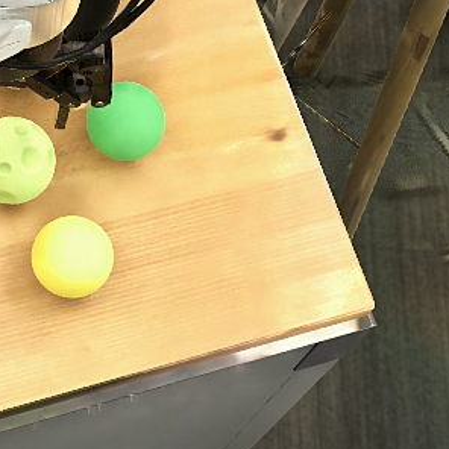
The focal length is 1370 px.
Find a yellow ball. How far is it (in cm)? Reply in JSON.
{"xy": [61, 246], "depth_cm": 97.9}
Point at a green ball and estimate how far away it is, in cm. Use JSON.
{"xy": [134, 122], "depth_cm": 102.7}
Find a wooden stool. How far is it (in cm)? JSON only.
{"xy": [314, 46], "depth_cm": 205.1}
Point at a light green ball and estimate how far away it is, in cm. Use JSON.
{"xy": [23, 166], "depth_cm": 99.5}
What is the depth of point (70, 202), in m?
1.06
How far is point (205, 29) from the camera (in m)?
1.13
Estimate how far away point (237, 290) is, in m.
1.05
